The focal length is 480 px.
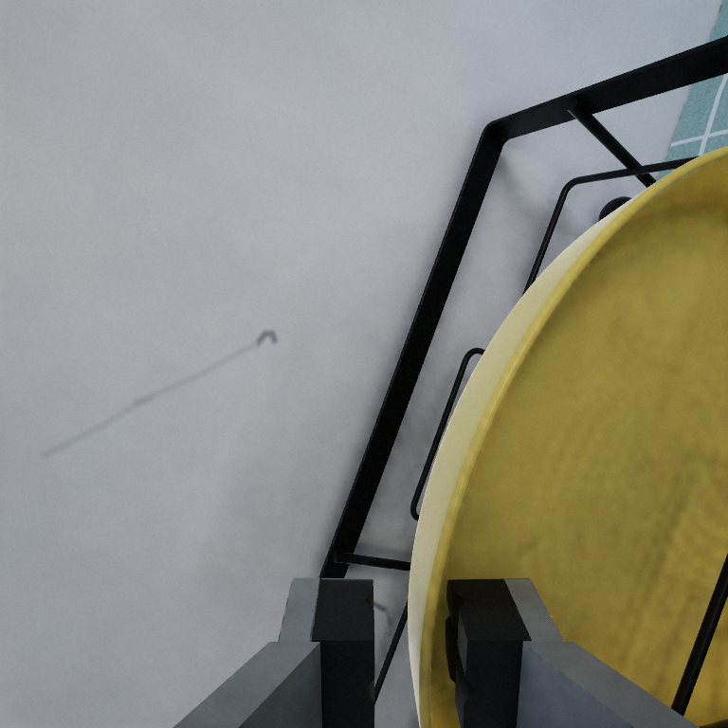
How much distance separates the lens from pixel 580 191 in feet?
0.873

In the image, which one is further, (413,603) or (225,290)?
(225,290)

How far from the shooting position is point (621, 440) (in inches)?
5.09

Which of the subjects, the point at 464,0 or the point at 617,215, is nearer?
the point at 617,215

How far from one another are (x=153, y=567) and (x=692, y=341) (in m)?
0.206

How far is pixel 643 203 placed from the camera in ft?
0.279

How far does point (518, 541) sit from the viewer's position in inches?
4.59

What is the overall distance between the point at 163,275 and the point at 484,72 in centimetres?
17.2

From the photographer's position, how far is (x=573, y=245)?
0.094m

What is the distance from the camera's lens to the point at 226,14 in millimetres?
171

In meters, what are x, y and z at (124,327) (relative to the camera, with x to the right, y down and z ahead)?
(-0.086, -0.013, 0.174)

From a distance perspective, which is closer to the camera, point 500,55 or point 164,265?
point 164,265

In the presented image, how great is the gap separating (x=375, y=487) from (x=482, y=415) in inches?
6.32

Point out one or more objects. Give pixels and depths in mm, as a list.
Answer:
- black dish rack (336, 561): 223 mm

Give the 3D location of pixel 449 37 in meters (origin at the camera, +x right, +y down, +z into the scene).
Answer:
(0.038, -0.144, 0.213)

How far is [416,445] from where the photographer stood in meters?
0.245

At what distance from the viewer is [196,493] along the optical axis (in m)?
0.197

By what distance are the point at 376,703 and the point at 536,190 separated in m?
0.289
